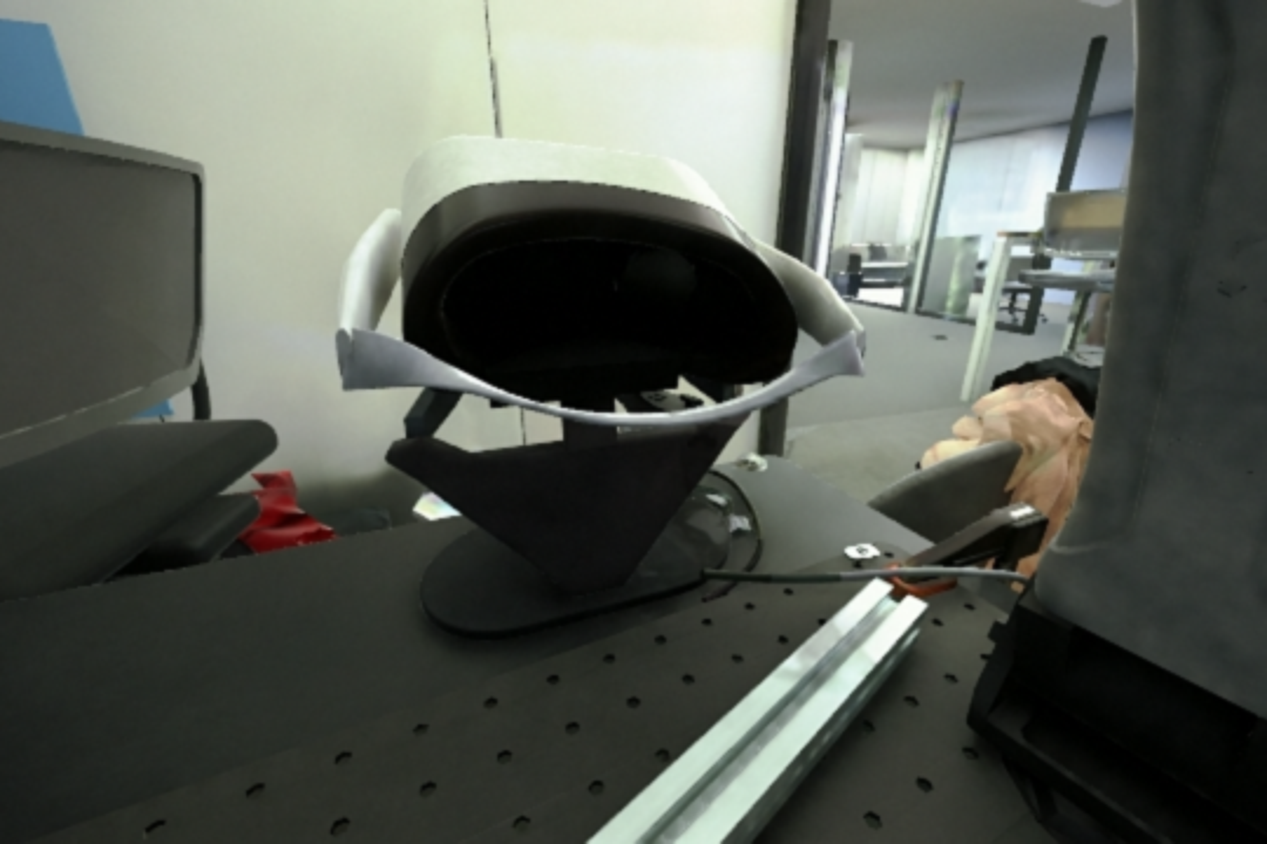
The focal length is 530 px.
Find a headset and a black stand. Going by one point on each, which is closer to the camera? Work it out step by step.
Headset: at (660, 240), depth ≈ 22.6 cm
Black stand: at (634, 505), depth ≈ 27.7 cm
Depths: 22.6 < 27.7
Closer to the camera: headset
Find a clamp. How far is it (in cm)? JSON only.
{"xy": [1003, 526], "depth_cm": 29.1}
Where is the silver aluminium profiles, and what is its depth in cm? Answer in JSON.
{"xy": [712, 793], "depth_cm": 16.2}
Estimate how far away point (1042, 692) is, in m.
0.185
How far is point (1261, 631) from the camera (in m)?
0.119
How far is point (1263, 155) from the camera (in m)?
0.082
